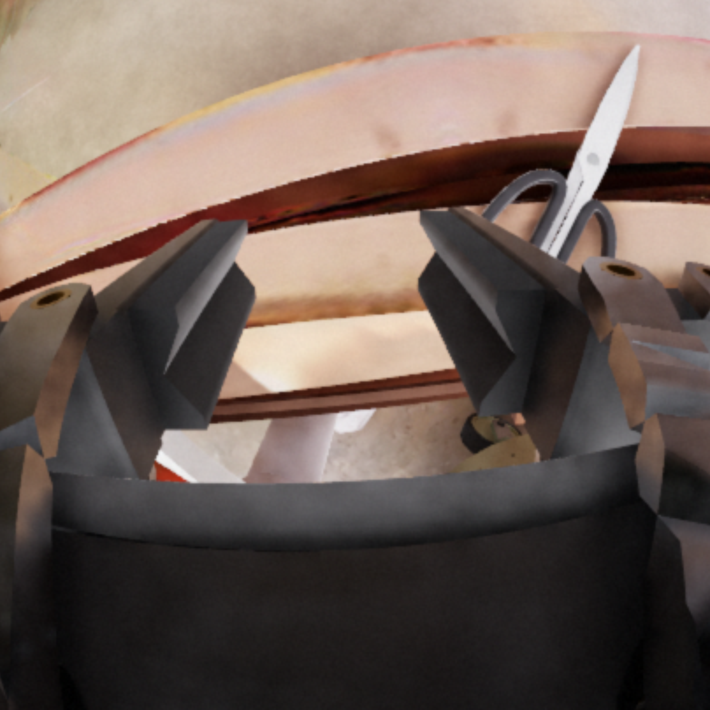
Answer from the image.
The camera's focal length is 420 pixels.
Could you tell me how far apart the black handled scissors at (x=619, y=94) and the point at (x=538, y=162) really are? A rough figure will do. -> Between the black handled scissors at (x=619, y=94) and the point at (x=538, y=162), the distance is 9 centimeters.
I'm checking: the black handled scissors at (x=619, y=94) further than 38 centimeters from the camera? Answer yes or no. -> No.
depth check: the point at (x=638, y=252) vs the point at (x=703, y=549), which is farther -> Between the point at (x=638, y=252) and the point at (x=703, y=549), the object deeper in the scene is the point at (x=638, y=252).
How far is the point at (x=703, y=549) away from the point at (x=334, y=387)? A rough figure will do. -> The distance separating the point at (x=703, y=549) and the point at (x=334, y=387) is roughly 38 centimeters.
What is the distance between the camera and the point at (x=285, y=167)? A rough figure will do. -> From the lens, the point at (x=285, y=167) is about 22 centimeters away.
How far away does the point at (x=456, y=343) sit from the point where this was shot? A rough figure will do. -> The camera sees the point at (x=456, y=343) at a depth of 8 centimeters.
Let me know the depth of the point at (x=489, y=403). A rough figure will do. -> The estimated depth of the point at (x=489, y=403) from the camera is 6 centimeters.
